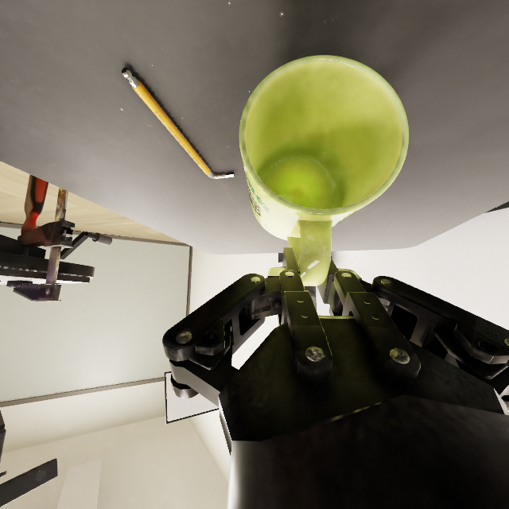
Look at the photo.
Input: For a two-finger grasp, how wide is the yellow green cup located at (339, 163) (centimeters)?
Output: 8.0 cm.
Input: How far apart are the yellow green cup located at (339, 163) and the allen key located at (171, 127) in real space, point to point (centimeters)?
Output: 15.6 cm.
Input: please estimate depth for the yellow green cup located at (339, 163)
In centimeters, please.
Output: 19.7 cm.
